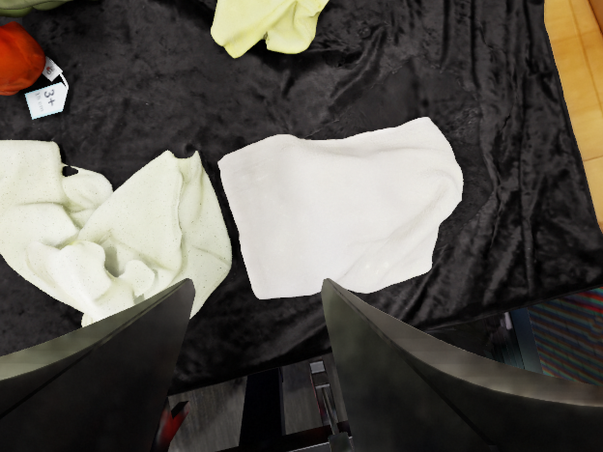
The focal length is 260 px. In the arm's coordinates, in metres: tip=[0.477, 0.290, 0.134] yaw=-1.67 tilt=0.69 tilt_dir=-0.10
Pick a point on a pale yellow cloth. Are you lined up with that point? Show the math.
Pale yellow cloth: at (250, 11)
Where the gripper would land, going straight down: (264, 236)
Error right in the picture ≈ -0.016 m
Error up in the picture ≈ 0.247 m
Picture right, in the arm's axes = (cos(yaw), sin(yaw)) = (cos(-1.67), sin(-1.67)) = (-0.099, -0.995)
Picture up, in the arm's axes = (-sin(yaw), cos(yaw)) = (0.995, -0.099)
Move = error right × picture right + error up × picture up = -0.016 × (-0.099, -0.995) + 0.247 × (0.995, -0.099) = (0.247, -0.009) m
Target = tip + move = (0.477, 0.290) + (0.247, -0.009) = (0.724, 0.281) m
Distance to move = √(0.247² + (-0.009)²) = 0.247 m
Lined up (within 0.02 m)? 0.247 ≥ 0.02, so no
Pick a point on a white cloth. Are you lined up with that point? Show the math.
White cloth: at (294, 217)
Where the gripper would land, going straight down: (264, 236)
Error right in the picture ≈ 0.034 m
Error up in the picture ≈ 0.021 m
Picture right, in the arm's axes = (cos(yaw), sin(yaw)) = (cos(-1.67), sin(-1.67)) = (-0.099, -0.995)
Picture up, in the arm's axes = (-sin(yaw), cos(yaw)) = (0.995, -0.099)
Move = error right × picture right + error up × picture up = 0.034 × (-0.099, -0.995) + 0.021 × (0.995, -0.099) = (0.018, -0.036) m
Target = tip + move = (0.477, 0.290) + (0.018, -0.036) = (0.495, 0.254) m
Distance to move = √(0.018² + (-0.036)²) = 0.040 m
Lined up (within 0.02 m)? 0.040 ≥ 0.02, so no
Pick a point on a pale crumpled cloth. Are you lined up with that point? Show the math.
Pale crumpled cloth: at (60, 254)
Where the gripper would land, going straight down: (264, 236)
Error right in the picture ≈ -0.194 m
Error up in the picture ≈ -0.011 m
Picture right, in the arm's axes = (cos(yaw), sin(yaw)) = (cos(-1.67), sin(-1.67)) = (-0.099, -0.995)
Picture up, in the arm's axes = (-sin(yaw), cos(yaw)) = (0.995, -0.099)
Move = error right × picture right + error up × picture up = -0.194 × (-0.099, -0.995) + (-0.011) × (0.995, -0.099) = (0.008, 0.194) m
Target = tip + move = (0.477, 0.290) + (0.008, 0.194) = (0.485, 0.484) m
Distance to move = √(0.008² + 0.194²) = 0.194 m
Lined up (within 0.02 m)? 0.194 ≥ 0.02, so no
